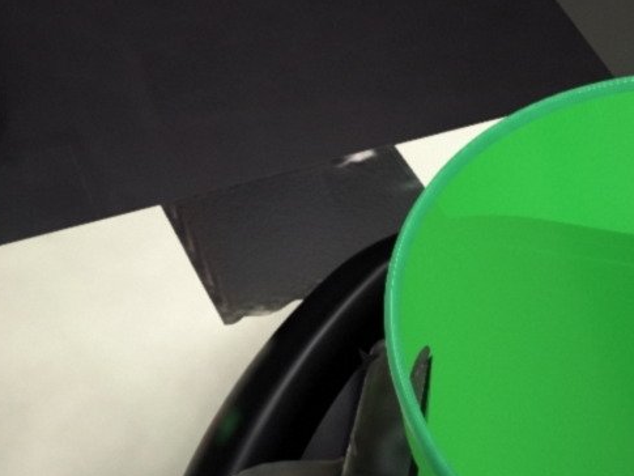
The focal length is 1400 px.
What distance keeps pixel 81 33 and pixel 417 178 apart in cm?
13.8

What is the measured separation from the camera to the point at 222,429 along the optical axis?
200mm

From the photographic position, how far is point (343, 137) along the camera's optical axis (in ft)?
1.18

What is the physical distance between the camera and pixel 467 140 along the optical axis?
292mm

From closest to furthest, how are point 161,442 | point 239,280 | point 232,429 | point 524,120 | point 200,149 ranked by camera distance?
point 524,120, point 232,429, point 161,442, point 239,280, point 200,149

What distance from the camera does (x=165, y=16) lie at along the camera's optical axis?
39.1 centimetres

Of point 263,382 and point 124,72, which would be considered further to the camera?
point 124,72

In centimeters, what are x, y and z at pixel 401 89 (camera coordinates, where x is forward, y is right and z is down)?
(37.2, 2.2, -3.9)

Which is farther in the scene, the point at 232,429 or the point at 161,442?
the point at 161,442

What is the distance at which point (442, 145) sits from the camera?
29.0cm

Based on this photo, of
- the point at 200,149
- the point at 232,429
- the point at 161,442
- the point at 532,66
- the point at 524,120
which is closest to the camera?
the point at 524,120

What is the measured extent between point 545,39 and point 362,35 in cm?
5.1

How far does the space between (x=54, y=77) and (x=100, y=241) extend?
113 millimetres

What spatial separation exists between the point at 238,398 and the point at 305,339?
1.4 centimetres

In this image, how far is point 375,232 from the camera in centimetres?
27.2

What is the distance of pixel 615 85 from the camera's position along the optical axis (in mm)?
160

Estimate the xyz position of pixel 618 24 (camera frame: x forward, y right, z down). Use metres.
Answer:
(1.557, 0.337, -0.239)

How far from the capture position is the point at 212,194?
279 millimetres

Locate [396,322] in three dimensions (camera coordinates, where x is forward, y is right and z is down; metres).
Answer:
(0.135, 0.008, 0.008)

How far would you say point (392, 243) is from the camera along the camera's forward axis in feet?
0.74

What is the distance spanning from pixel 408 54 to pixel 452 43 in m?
0.01

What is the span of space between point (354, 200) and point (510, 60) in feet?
0.40

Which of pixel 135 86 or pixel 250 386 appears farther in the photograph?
pixel 135 86
